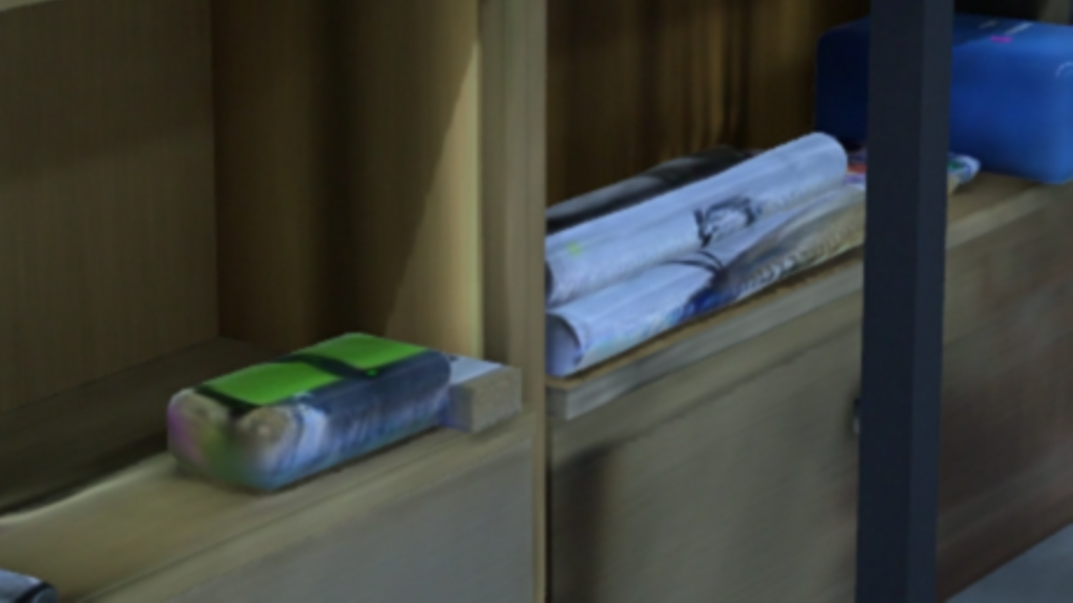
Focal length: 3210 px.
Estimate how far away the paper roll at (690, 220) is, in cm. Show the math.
Physical span: about 5.2 cm
Endpoints: (677, 188), (702, 248)
Span in the image = sqrt((702 - 677)^2 + (248 - 188)^2) = 65 px
Depth = focal length * physical span / span in the image = 3210 * 5.2 / 65 = 256.8 cm
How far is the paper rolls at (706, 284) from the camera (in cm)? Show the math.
Physical span: about 4.9 cm
Endpoints: (693, 254), (717, 309)
Span in the image = sqrt((717 - 693)^2 + (309 - 254)^2) = 60 px
Depth = focal length * physical span / span in the image = 3210 * 4.9 / 60 = 262.2 cm
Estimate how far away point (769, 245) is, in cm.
263.4
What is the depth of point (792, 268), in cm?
266.2
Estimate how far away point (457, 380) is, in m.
2.30
